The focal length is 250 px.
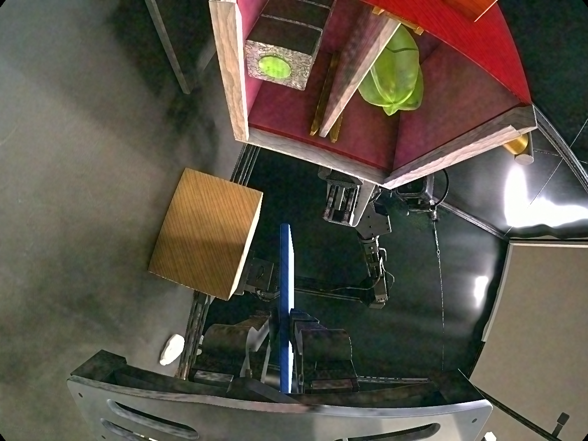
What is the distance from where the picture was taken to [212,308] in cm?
79.7

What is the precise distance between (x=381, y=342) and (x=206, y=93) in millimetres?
949

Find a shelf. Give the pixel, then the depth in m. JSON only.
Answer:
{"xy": [375, 28], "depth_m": 0.088}

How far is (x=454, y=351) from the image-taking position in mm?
879

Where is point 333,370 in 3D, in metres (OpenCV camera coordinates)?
(0.015, 0.056, 0.081)

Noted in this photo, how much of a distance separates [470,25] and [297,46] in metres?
0.086

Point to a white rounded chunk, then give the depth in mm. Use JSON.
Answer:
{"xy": [172, 353], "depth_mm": 377}

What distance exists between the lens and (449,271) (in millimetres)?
884

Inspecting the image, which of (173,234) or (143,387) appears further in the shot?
(173,234)

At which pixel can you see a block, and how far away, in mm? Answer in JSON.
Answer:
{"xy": [202, 241], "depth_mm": 262}

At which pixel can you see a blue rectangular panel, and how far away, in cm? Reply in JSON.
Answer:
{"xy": [286, 251], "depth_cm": 16.1}

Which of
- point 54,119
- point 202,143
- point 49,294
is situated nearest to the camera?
point 54,119

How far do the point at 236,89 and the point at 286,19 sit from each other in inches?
1.96

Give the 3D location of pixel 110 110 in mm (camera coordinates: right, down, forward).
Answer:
(-111, -67, 112)

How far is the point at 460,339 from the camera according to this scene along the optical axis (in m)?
0.891

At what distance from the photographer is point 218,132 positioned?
1.174 ft

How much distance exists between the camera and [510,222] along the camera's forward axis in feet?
2.506

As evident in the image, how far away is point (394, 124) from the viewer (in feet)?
0.691

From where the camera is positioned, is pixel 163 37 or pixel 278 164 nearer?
pixel 163 37

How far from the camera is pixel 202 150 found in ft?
1.042

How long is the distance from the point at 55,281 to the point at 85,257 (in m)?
0.032
